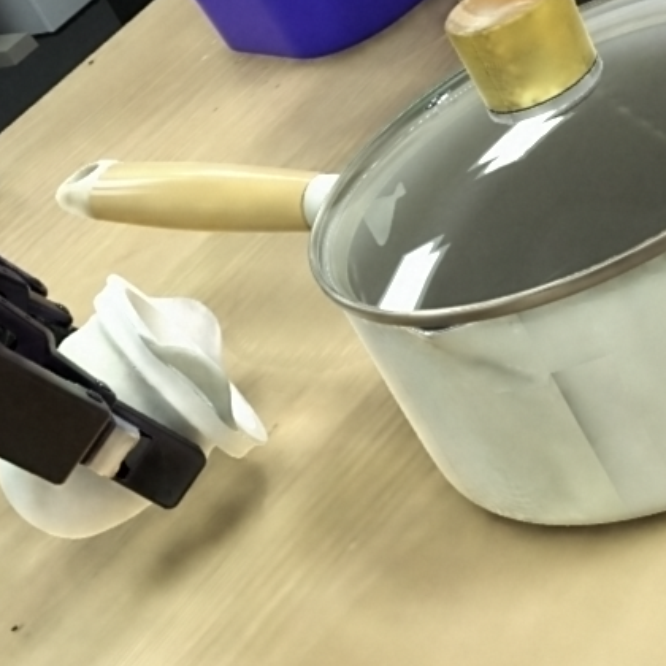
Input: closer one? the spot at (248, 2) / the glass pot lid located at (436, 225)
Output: The glass pot lid located at (436, 225) sits closer.
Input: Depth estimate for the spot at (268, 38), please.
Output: That's 97.6 cm.
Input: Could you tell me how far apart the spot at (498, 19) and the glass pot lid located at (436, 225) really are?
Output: About 5.9 cm.
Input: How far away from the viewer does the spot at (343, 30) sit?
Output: Its depth is about 94.1 cm.
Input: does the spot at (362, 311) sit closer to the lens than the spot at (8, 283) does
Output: Yes
